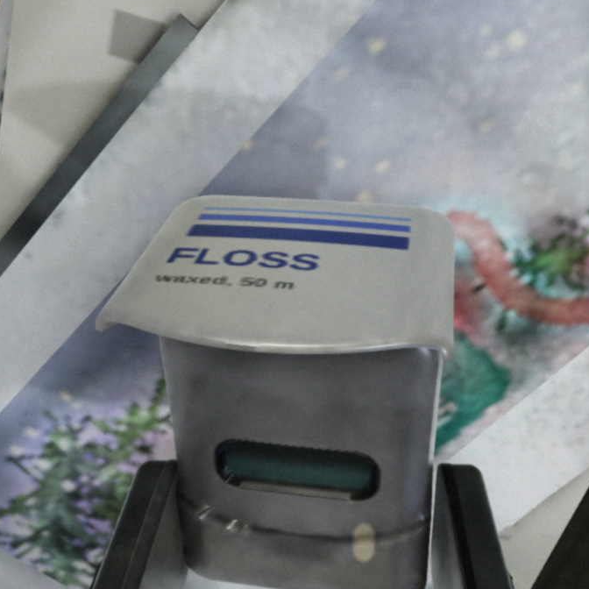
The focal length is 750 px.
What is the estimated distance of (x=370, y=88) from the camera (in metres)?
0.13

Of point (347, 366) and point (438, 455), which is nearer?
point (347, 366)

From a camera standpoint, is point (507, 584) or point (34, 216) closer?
point (507, 584)

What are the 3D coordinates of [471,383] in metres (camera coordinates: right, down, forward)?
(0.037, 0.018, 0.155)

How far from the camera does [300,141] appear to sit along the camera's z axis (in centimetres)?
13.1

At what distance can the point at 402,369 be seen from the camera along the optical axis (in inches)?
3.71

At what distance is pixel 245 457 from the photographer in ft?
0.35

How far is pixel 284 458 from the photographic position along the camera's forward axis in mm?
107

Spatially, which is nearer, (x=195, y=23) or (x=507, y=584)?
(x=507, y=584)

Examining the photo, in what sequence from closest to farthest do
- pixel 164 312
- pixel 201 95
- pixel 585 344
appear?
pixel 164 312 → pixel 201 95 → pixel 585 344

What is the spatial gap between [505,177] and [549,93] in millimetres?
16

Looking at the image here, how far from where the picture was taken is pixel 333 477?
107 mm

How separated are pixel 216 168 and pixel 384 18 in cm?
3.9

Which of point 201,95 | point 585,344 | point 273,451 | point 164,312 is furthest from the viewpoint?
point 585,344

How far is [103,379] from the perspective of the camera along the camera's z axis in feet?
0.51

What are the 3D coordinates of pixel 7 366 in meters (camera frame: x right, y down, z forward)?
(-0.059, 0.015, 0.154)

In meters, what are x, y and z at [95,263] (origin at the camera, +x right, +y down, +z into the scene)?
(-0.038, -0.006, 0.143)

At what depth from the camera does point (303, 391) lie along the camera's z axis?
0.10 m

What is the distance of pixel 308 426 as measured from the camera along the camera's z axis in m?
0.10

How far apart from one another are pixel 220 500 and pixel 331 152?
6.2 cm

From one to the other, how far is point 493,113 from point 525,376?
5.6 centimetres

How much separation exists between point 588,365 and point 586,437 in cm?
1.9
